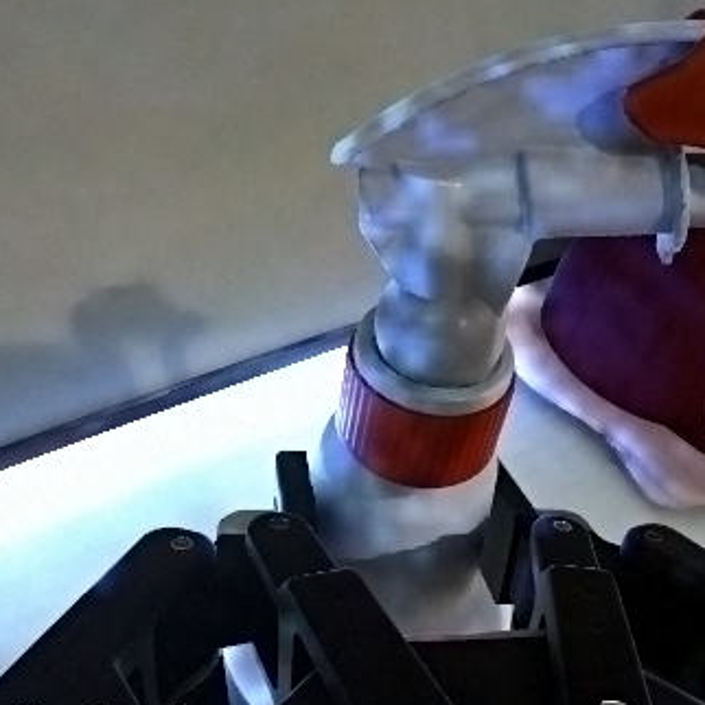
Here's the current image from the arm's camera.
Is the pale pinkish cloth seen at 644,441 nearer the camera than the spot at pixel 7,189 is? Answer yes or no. no
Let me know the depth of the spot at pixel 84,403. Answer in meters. roughly 0.424m
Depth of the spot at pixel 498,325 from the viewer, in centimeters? roughly 11.4cm
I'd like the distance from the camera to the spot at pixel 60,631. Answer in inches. roughly 3.4in
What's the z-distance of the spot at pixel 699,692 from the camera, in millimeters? roughly 108mm
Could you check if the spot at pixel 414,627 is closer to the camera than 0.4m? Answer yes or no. yes
